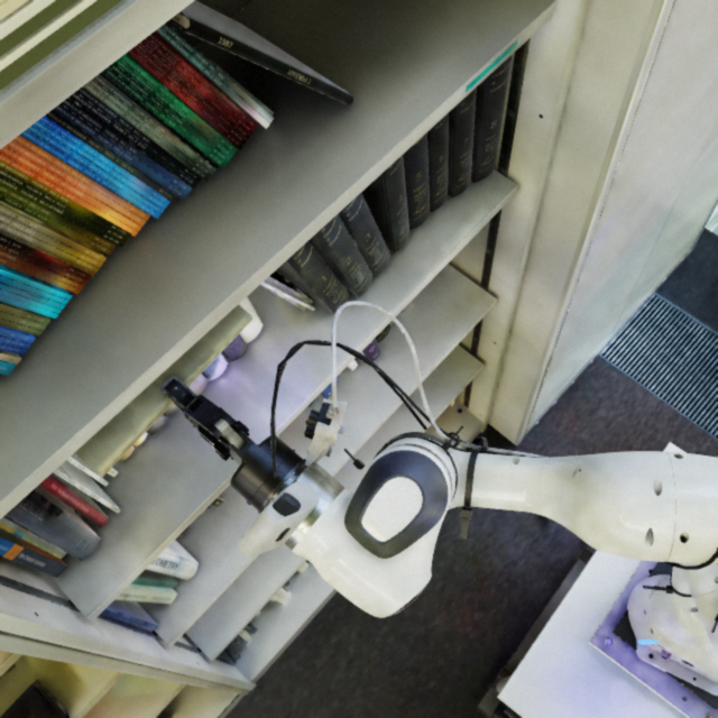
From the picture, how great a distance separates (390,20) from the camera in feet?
3.287

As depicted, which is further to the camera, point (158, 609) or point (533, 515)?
point (533, 515)

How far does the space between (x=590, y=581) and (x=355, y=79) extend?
101.9cm

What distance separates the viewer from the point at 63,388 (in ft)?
2.661

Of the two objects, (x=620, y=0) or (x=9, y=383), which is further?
(x=620, y=0)

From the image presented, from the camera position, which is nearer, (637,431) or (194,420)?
(194,420)

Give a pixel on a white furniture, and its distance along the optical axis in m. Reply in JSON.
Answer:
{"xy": [632, 204], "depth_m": 1.499}

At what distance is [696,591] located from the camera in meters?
1.130

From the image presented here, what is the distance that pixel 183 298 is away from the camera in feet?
2.784

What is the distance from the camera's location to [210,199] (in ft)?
2.961

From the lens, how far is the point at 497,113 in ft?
3.994

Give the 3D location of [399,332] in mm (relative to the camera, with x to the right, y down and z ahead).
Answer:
(86, -56, 1680)

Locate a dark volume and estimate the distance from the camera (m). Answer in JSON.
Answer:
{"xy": [438, 159], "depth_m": 1.212}

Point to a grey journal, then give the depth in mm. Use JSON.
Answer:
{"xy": [111, 97], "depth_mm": 727}

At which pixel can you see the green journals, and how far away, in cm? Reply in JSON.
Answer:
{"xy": [139, 77], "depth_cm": 73.8}

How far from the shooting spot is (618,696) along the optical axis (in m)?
1.408

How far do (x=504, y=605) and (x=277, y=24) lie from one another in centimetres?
170.5

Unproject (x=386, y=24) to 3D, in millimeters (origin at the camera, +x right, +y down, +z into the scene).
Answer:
(35, -420, 1000)

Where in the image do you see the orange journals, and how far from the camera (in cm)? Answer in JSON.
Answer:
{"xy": [19, 159], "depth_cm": 70.1}

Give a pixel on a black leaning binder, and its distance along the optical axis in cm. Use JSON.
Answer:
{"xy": [187, 20], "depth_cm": 67.5}

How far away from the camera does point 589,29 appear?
1.046 metres

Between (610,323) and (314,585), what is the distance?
1.110 metres

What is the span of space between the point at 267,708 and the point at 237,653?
216 mm
